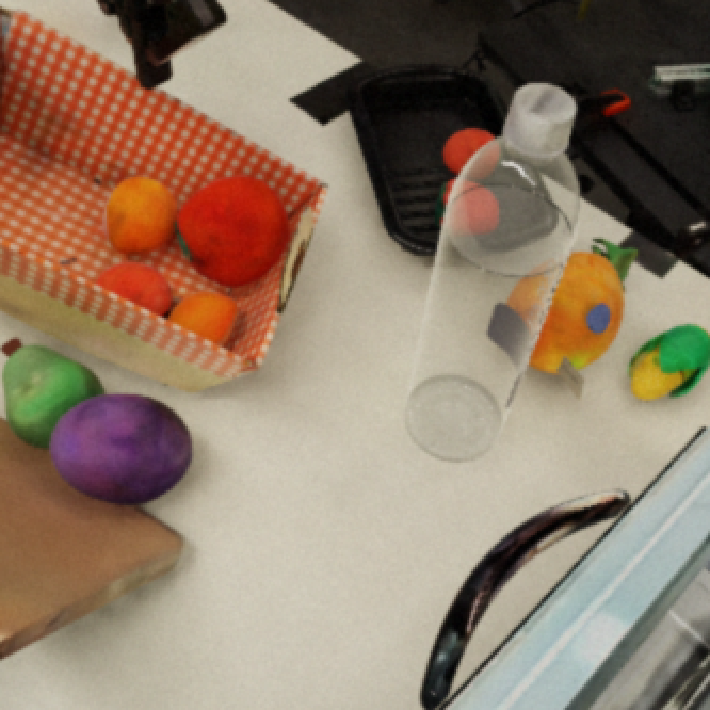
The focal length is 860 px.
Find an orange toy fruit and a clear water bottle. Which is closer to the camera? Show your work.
Orange toy fruit: at (131, 207), depth ≈ 61.0 cm
Clear water bottle: at (502, 273), depth ≈ 45.2 cm
Compare the depths: 45.2 < 61.0
Answer: clear water bottle
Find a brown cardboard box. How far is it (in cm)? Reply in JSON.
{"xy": [28, 555], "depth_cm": 44.7}
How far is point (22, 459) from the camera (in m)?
0.545
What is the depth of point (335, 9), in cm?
234.0
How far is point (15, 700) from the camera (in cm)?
48.4
